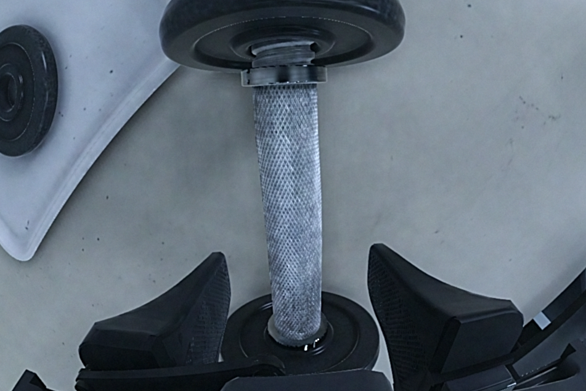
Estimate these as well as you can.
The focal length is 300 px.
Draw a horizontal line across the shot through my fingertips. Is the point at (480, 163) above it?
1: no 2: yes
2

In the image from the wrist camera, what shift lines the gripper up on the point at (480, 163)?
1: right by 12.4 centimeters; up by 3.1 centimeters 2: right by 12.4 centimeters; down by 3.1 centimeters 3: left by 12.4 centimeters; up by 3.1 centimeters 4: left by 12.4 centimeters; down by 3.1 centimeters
1

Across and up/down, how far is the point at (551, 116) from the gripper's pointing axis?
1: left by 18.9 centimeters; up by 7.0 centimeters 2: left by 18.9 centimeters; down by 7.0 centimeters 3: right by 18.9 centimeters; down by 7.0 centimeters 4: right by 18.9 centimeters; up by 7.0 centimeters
4

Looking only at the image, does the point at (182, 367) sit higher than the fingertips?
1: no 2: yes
1

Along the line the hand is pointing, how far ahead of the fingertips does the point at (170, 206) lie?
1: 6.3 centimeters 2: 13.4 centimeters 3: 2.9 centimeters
1

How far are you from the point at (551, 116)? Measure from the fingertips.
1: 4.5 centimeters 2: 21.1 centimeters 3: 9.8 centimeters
2

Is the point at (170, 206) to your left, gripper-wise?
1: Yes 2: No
1

